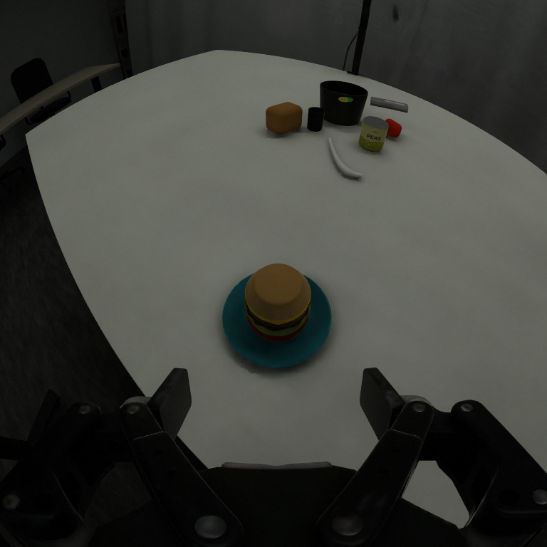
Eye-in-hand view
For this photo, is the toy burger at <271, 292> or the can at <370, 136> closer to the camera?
Going with the toy burger.
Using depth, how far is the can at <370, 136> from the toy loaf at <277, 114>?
About 15.6 cm apart.
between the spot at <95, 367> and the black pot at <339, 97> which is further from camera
The spot at <95, 367> is the farther one.
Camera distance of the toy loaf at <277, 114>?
Around 39.9 cm.
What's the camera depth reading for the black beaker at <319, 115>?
Looks like 41.5 cm.
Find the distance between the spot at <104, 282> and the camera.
Roughly 26.9 cm from the viewpoint.
